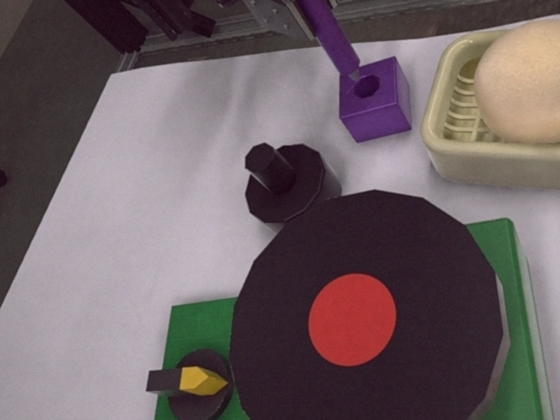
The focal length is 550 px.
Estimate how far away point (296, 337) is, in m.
0.21
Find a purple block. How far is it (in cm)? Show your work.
Position in the image: (380, 93)
Opposite edges: (365, 64), (382, 136)
Apparent size = √((382 − 365)² + (136 − 64)²) = 74 px
Physical size ≈ 4.9 cm
Distance = focal length × physical size ÷ apparent size = 550 × 4.9 ÷ 74 = 36.4 cm
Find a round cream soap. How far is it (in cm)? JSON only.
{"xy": [534, 68], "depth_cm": 27.3}
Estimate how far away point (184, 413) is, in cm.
32.4
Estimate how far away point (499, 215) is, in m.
0.31
